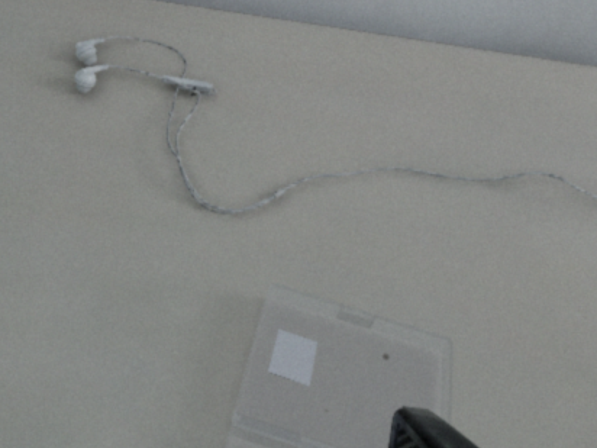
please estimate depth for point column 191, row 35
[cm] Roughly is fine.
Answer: Roughly 59 centimeters.
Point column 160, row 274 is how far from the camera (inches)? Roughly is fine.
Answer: Roughly 16 inches.
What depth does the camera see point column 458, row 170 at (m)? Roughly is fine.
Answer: Roughly 0.55 meters.
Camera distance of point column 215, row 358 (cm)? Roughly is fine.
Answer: Roughly 37 centimeters.
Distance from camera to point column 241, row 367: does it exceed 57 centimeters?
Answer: No.
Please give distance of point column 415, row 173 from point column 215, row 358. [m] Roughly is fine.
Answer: Roughly 0.24 meters.
